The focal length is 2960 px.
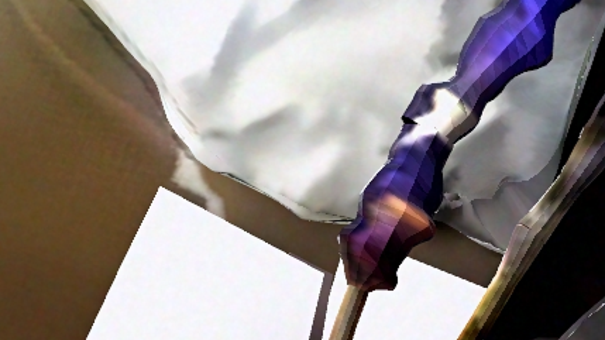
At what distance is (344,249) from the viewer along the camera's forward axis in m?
1.076

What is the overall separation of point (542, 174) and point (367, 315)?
104 mm

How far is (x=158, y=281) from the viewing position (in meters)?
1.197

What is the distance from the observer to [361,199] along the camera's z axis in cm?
107.8

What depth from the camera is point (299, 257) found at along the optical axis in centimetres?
121.4

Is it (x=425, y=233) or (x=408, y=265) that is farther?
(x=408, y=265)

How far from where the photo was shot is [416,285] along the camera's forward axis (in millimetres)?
1221

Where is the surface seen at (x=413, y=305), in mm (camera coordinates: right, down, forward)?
(46, 56, 1217)

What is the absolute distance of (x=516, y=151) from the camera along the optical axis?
1.254 meters

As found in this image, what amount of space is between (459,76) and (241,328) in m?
0.163

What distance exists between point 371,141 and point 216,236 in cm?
8.0

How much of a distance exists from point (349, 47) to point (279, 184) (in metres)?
0.069

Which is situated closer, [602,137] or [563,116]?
[602,137]

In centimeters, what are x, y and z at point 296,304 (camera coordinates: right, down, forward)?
(-0.2, 5.4, 120.6)

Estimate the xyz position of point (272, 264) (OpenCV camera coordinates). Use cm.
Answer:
(-1.2, 3.9, 121.0)

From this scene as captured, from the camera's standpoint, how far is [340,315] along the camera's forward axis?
1.076 m

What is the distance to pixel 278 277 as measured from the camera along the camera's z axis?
1208 mm

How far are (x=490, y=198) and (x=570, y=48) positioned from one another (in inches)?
3.17

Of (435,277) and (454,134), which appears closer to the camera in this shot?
(454,134)

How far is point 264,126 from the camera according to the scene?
1234mm

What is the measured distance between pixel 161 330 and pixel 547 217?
194 mm
